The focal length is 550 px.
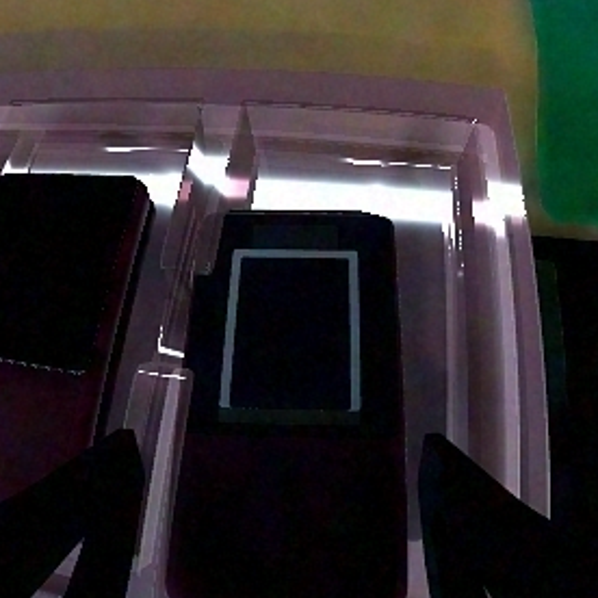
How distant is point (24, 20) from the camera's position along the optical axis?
0.673 ft

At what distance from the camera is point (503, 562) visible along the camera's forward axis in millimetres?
57

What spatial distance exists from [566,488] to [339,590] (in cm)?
20.7

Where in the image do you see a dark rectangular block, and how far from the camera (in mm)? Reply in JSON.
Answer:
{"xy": [261, 499], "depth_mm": 114}

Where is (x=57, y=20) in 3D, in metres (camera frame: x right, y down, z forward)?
(-0.110, -0.122, 0.206)

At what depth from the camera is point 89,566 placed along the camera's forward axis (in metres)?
0.09

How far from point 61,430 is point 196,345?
3.9cm

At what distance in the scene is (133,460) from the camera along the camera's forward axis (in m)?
0.10

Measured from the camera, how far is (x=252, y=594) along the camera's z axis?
0.10m

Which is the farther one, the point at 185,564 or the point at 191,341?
the point at 191,341

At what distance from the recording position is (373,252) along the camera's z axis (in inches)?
5.47

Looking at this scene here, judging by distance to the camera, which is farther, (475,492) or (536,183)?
(536,183)

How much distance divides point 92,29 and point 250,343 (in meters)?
0.17

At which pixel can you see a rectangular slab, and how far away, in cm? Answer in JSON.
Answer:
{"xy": [40, 287], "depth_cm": 13.5}

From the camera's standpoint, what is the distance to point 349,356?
0.417ft

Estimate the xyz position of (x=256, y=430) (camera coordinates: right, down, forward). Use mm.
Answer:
(-9, 30, 120)

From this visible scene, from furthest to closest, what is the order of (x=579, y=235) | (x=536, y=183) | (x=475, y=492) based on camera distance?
(x=579, y=235) > (x=536, y=183) > (x=475, y=492)

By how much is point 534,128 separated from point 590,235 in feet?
0.40

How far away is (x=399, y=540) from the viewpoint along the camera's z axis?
10.9 cm
